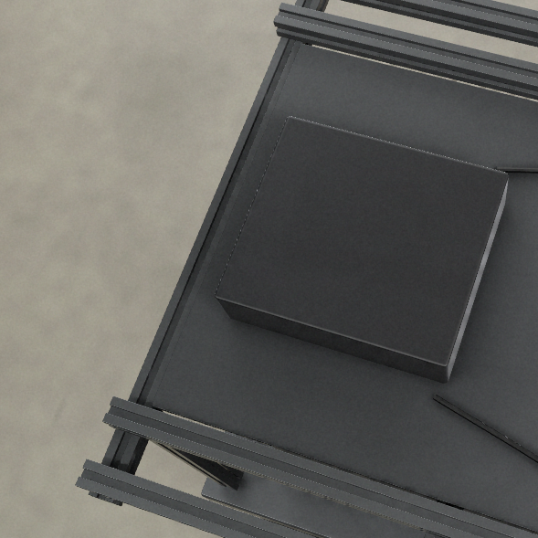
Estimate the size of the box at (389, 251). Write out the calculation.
Actual size ≈ 26.3 cm
Endpoints: (249, 209), (480, 279)
Size in the image = √((480 - 249)² + (279 - 209)²) = 241 px
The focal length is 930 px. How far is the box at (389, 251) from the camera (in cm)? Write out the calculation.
Distance from the camera = focal length × actual size / size in the image = 930 × 26.3 / 241 = 101.5 cm
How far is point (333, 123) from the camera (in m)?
1.13
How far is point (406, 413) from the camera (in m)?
1.01
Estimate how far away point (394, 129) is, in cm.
112.0
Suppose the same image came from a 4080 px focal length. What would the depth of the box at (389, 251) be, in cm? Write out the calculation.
Distance from the camera = focal length × actual size / size in the image = 4080 × 26.3 / 241 = 445.2 cm
